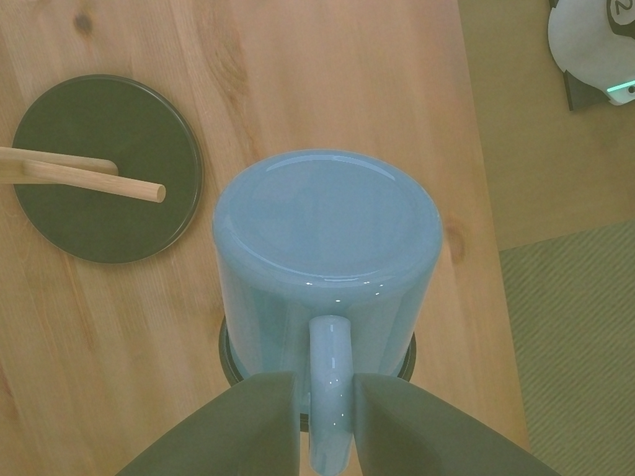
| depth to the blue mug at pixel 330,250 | 134 millimeters |
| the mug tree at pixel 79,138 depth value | 353 millimeters |
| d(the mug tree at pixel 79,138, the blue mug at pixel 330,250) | 306 millimeters |
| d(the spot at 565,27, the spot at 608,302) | 957 millimeters |
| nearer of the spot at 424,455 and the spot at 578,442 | The spot at 424,455 |
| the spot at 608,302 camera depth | 1185 millimeters |
